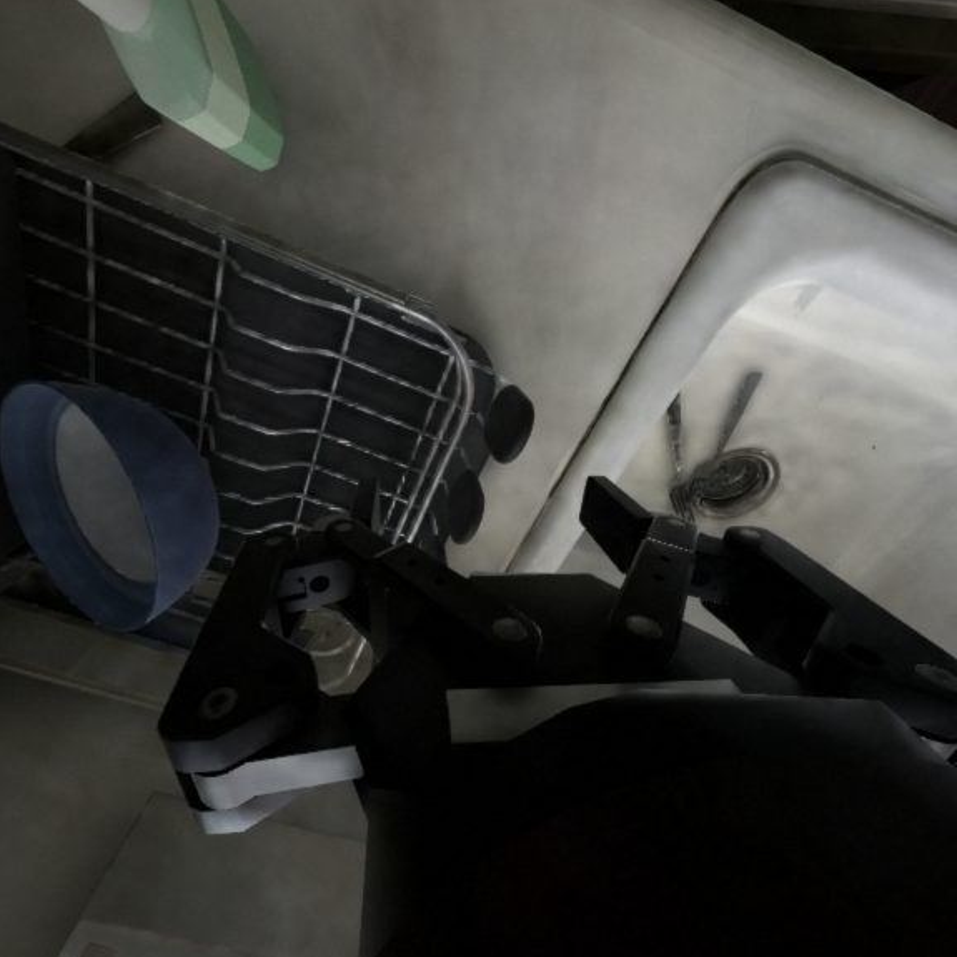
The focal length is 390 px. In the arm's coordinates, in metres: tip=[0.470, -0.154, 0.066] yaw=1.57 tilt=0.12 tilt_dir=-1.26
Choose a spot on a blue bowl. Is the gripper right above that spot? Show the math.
Blue bowl: pixel (140, 431)
Going straight down, the gripper lands at: (466, 410)
Gap right in the picture ≈ -0.192 m
Gap up in the picture ≈ 0.001 m
Picture right, in the arm's axes = (cos(yaw), sin(yaw)) = (cos(1.57), sin(1.57)) = (0.001, 1.000)
Picture up, in the arm's axes = (-sin(yaw), cos(yaw)) = (-1.000, 0.001)
Move = gap right × picture right + gap up × picture up = -0.192 × (0.001, 1.000) + 0.001 × (-1.000, 0.001) = (-0.001, -0.192) m
Goal = tip + move = (0.470, -0.154) + (-0.001, -0.192) = (0.469, -0.346) m
Distance to move = √((-0.001)² + (-0.192)²) = 0.192 m
Lined up (within 0.02 m)? 0.192 ≥ 0.02, so no
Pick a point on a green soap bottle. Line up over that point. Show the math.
Green soap bottle: pixel (170, 64)
Going straight down, the gripper lands at: (466, 410)
Gap right in the picture ≈ -0.143 m
Gap up in the picture ≈ 0.165 m
Picture right, in the arm's axes = (cos(yaw), sin(yaw)) = (cos(1.57), sin(1.57)) = (0.001, 1.000)
Picture up, in the arm's axes = (-sin(yaw), cos(yaw)) = (-1.000, 0.001)
Move = gap right × picture right + gap up × picture up = -0.143 × (0.001, 1.000) + 0.165 × (-1.000, 0.001) = (-0.165, -0.143) m
Goal = tip + move = (0.470, -0.154) + (-0.165, -0.143) = (0.305, -0.297) m
Distance to move = √((-0.165)² + (-0.143)²) = 0.218 m
Lined up already (within 0.02 m)? 0.218 ≥ 0.02, so no
